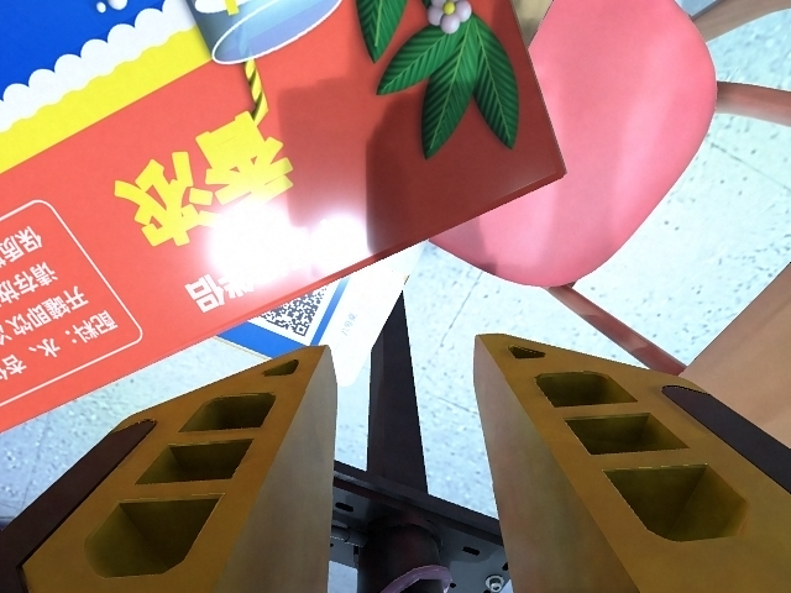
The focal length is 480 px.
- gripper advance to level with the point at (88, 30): 10.1 centimetres
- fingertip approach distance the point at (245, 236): 8.3 centimetres
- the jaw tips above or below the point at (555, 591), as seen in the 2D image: above
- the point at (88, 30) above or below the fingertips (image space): above
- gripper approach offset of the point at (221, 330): 7.3 centimetres
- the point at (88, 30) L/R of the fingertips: left
